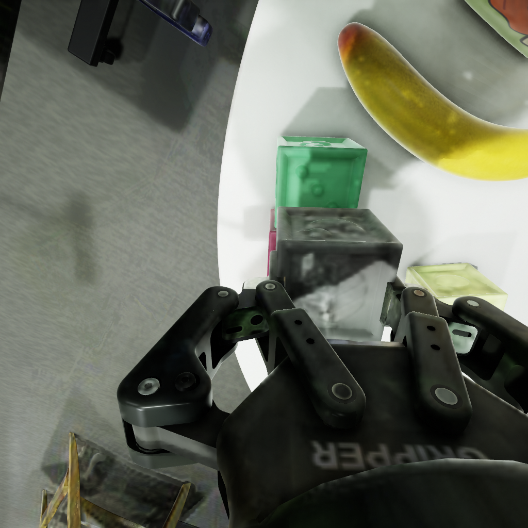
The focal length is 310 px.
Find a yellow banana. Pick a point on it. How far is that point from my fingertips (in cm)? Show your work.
Where the fingertips would meet: pixel (323, 265), depth ≈ 17.2 cm
Yellow banana: pixel (502, 148), depth ≈ 19.7 cm
Ahead = object depth - fingertip depth = 19.7 - 17.2 = 2.5 cm
Right of the fingertips ≈ 12.1 cm
Down from the fingertips ≈ -7.5 cm
Total distance = √(ahead² + right² + down²) = √(2.5² + 12.1² + (-7.5)²) = 14.5 cm
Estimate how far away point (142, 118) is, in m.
0.91
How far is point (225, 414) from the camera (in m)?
0.08
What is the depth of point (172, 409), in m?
0.08
